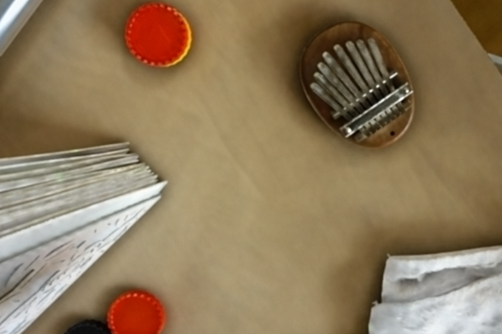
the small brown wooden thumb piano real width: 5.1 centimeters
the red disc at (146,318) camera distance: 27.4 centimeters
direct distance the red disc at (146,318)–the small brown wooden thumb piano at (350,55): 18.7 centimeters
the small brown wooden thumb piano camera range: 24.5 centimeters
